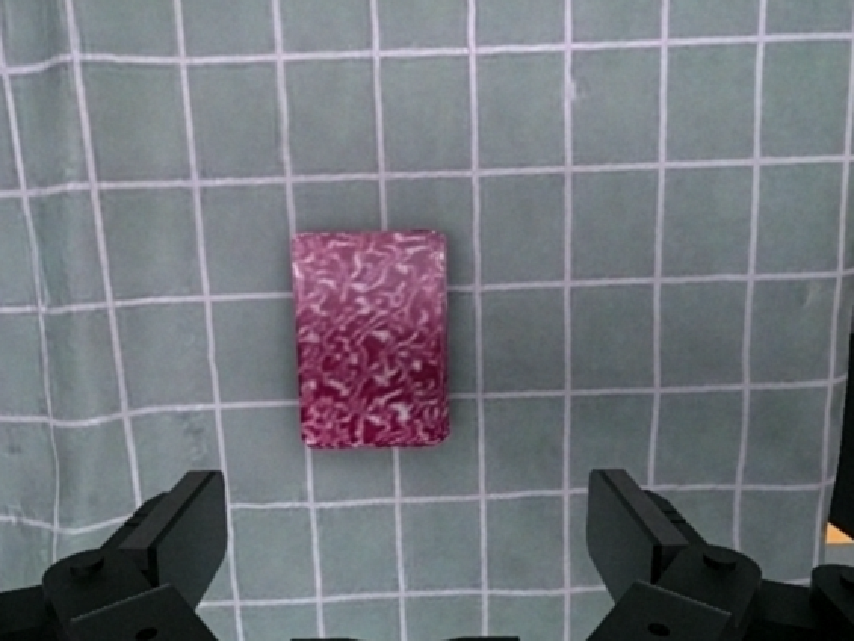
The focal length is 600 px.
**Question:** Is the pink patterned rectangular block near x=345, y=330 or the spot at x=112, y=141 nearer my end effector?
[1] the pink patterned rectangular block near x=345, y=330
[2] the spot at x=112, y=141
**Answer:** 1

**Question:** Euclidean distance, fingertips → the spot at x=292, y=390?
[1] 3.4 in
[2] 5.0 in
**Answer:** 2

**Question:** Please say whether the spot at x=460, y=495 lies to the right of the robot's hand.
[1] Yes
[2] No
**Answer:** 1

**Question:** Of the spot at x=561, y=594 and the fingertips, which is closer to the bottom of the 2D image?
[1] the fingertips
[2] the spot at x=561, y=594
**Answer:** 2

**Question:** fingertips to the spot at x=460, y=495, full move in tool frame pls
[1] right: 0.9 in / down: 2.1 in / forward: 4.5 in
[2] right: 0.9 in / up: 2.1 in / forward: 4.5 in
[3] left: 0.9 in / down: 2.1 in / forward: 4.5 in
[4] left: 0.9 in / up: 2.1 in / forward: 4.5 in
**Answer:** 1

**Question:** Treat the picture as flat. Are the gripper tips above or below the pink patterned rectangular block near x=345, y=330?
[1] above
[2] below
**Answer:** 2

